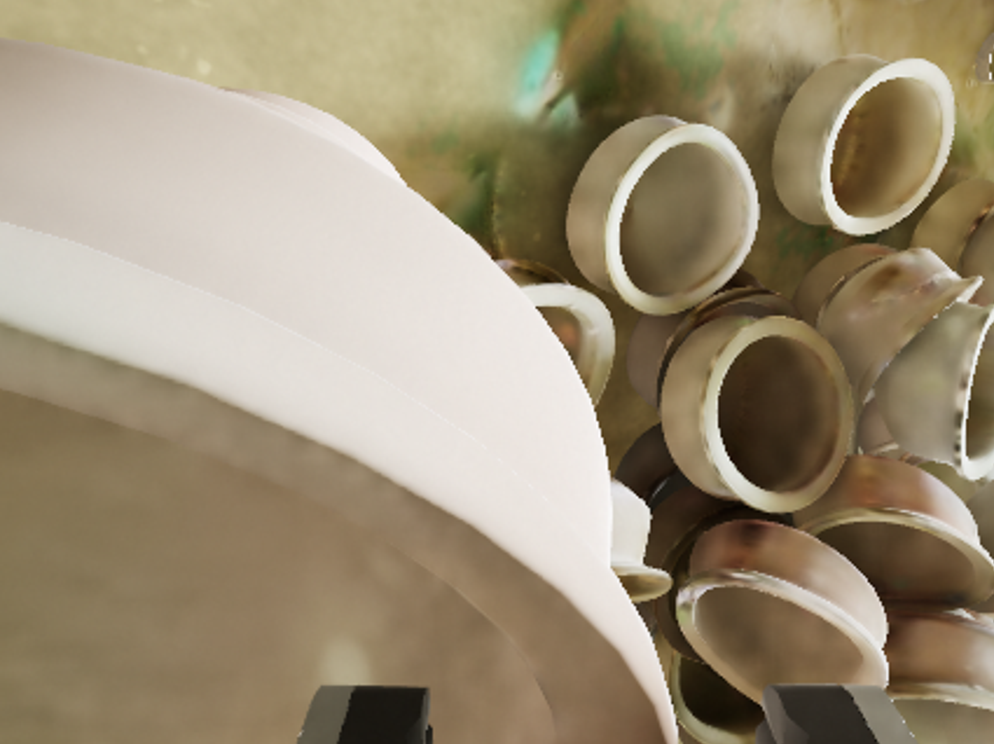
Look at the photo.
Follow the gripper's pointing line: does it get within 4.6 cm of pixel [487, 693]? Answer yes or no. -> Yes.
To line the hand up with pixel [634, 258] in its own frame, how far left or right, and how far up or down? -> Right by 7.6 cm / down by 3.0 cm.
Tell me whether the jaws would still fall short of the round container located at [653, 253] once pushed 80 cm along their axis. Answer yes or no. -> No.
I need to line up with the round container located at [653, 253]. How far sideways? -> Right by 9.2 cm.
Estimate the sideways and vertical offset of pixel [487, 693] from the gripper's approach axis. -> Left by 1.7 cm / down by 3.1 cm.
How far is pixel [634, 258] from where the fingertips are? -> 37.9 cm.
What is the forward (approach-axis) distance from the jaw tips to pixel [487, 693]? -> 2.5 cm.
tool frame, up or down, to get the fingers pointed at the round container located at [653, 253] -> Down.
